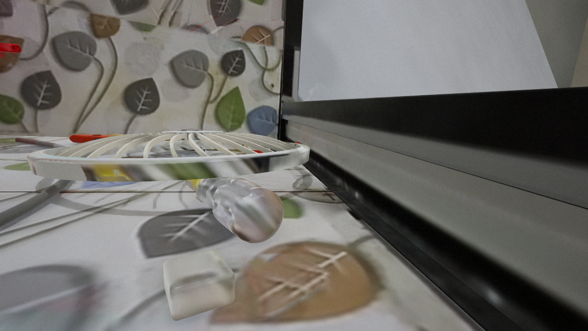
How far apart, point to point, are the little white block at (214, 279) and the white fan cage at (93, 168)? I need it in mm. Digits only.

97

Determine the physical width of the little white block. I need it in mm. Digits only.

19

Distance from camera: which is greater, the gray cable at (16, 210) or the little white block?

gray cable

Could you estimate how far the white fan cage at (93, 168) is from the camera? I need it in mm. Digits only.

133

